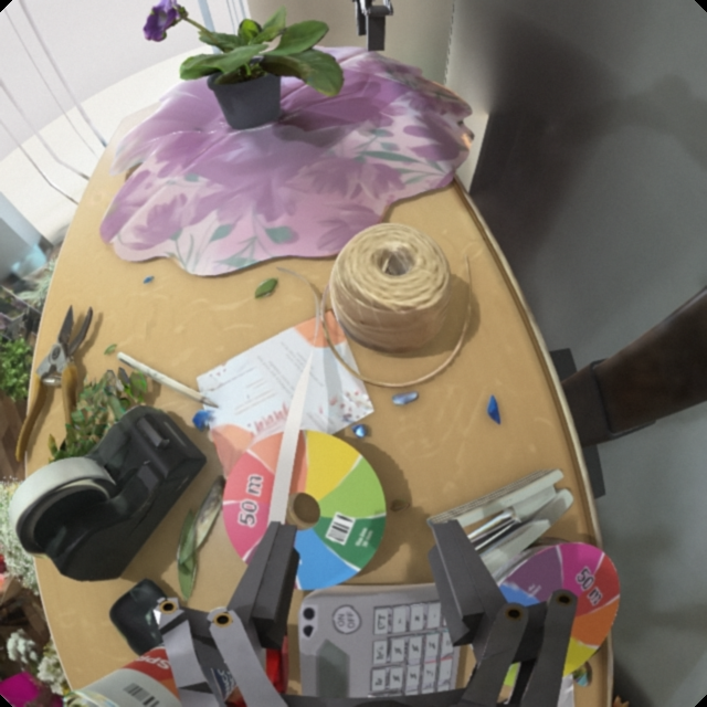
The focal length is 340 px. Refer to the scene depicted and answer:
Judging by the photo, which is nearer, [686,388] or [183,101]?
[686,388]

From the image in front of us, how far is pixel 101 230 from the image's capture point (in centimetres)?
38.4

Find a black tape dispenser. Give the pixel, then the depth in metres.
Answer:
(92,549), 0.174 metres

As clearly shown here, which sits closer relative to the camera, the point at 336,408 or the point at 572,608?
the point at 572,608

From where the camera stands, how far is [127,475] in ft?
0.75

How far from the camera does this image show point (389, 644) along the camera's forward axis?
179mm

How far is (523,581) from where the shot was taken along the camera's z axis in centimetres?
18.4

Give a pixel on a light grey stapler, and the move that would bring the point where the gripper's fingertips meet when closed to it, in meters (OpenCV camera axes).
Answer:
(521, 513), offset (0.123, 0.034, 0.070)

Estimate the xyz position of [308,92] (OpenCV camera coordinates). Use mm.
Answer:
(-82, -481, 491)

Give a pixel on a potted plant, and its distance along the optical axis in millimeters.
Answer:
[250, 85], 372 millimeters

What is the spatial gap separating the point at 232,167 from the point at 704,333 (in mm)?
646

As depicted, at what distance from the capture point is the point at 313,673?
6.41 inches

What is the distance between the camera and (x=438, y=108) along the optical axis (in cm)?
44.8

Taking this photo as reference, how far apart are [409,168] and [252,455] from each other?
1.232 ft

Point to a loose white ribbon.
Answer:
(277, 512)

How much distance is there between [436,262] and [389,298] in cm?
4.9

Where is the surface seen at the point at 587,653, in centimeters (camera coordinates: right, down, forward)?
(19.0, 24.4, 14.9)

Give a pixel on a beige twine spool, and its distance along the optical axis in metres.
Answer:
[392,286], 0.226 metres

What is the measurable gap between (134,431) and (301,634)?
20.4 cm

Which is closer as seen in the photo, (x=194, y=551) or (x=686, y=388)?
(x=194, y=551)

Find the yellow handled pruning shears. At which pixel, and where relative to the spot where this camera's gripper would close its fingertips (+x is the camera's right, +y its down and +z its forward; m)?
(61, 349), offset (-0.355, -0.091, 0.154)

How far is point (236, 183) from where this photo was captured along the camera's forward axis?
1.290ft

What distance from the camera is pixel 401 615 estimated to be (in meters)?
0.19
